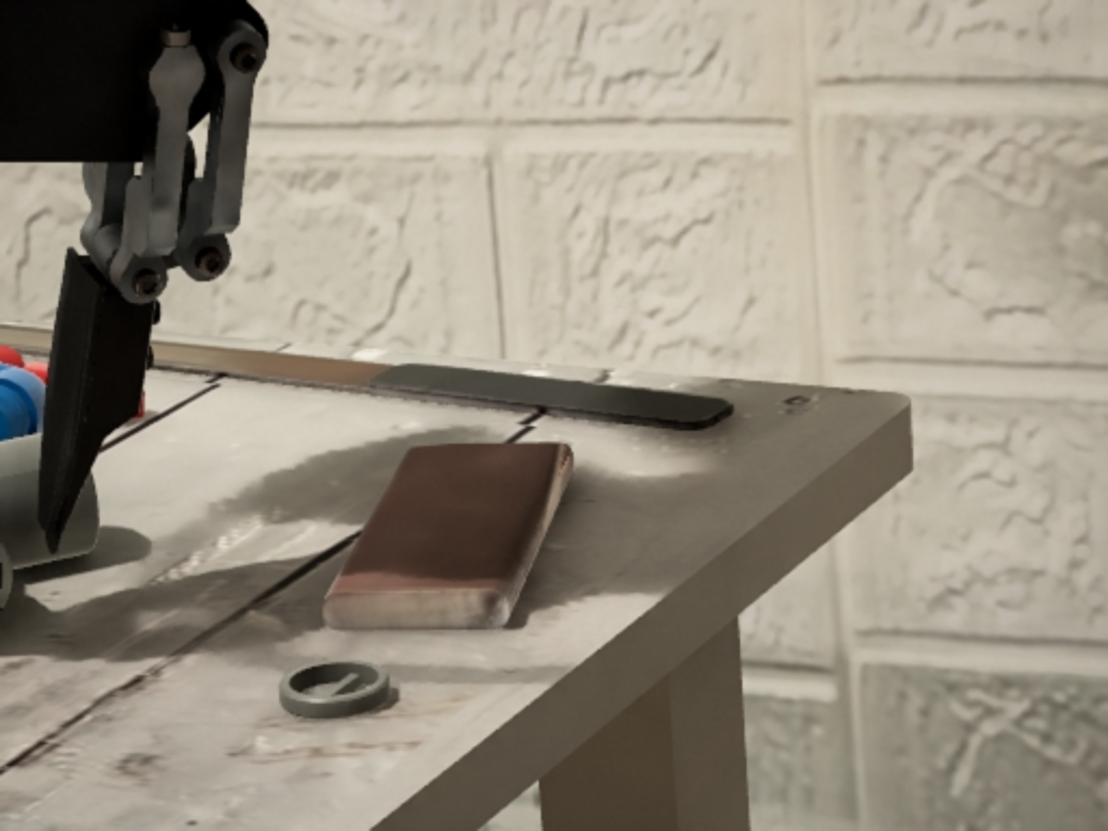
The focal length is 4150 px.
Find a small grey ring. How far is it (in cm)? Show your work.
Pixel: (332, 700)
Edges: (279, 689), (388, 689)
Size in the image = 388 - 279 = 109 px
Real size ≈ 2.0 cm
Distance = focal length * real size / size in the image = 4150 * 2.0 / 109 = 76.1 cm
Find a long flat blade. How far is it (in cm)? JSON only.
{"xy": [684, 414], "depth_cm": 92.5}
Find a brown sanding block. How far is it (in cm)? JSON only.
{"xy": [485, 498], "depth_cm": 86.2}
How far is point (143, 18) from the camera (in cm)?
77.2
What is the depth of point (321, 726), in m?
0.769
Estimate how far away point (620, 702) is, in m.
0.809
